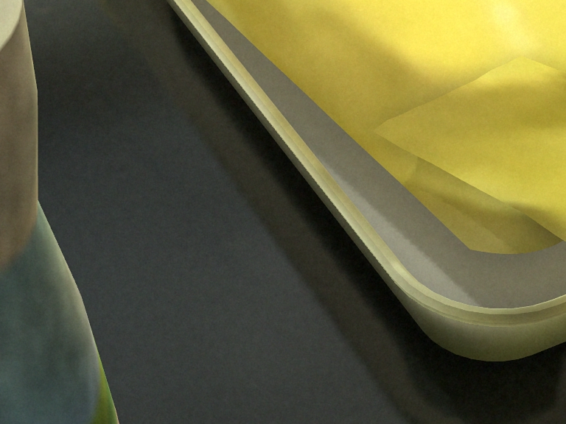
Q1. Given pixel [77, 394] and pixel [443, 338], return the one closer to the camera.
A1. Pixel [77, 394] is nearer.

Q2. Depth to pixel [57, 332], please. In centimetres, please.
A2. I'd say 23 centimetres.

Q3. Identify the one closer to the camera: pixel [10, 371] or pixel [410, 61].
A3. It looks like pixel [10, 371] is nearer.

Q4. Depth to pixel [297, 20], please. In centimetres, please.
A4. 38 centimetres or so.

